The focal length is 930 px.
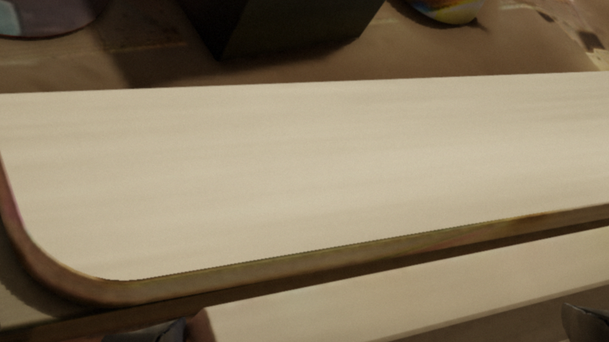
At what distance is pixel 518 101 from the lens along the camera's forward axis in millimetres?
538

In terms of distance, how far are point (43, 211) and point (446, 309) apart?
0.563 ft

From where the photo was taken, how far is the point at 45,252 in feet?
1.128

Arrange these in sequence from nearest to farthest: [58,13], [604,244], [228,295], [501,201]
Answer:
[604,244], [228,295], [501,201], [58,13]

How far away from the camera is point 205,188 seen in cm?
39.6

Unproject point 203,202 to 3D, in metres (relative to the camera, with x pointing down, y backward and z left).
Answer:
(0.013, -0.390, 0.043)

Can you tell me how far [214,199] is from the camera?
1.292ft

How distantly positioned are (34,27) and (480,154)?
246 millimetres

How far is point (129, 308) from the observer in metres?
0.367

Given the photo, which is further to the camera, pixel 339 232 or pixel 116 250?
pixel 339 232

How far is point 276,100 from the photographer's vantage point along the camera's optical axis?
450 mm

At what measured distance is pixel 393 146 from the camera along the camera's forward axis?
1.526 ft

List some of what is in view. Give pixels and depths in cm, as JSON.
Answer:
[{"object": "board", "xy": [134, 186], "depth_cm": 38.0}]

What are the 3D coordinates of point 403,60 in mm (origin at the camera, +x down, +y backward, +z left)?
(-74, -620, -67)

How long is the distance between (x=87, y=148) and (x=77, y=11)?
158 mm

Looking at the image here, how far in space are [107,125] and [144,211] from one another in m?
0.046

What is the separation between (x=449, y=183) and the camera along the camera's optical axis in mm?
464

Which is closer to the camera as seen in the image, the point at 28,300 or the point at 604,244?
the point at 604,244
